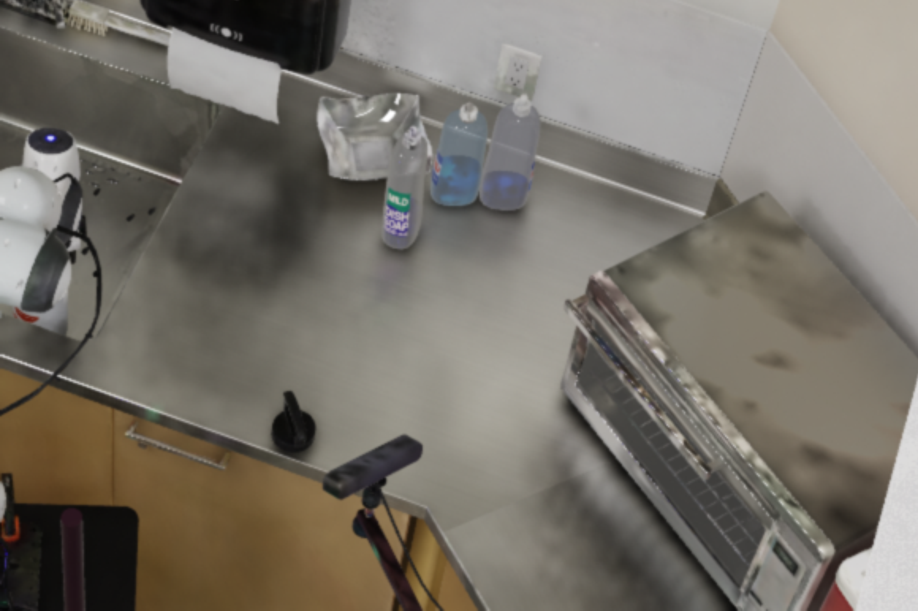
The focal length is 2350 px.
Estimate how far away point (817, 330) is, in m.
3.532
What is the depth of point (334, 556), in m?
3.904
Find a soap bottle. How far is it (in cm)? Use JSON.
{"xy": [512, 176], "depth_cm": 392.2}
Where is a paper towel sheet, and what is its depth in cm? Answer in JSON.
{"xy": [219, 64], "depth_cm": 385.3}
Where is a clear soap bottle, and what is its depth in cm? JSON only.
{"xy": [402, 217], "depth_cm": 385.1}
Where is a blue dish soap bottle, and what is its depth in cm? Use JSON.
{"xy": [456, 184], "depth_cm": 393.8}
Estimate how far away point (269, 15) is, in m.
3.726
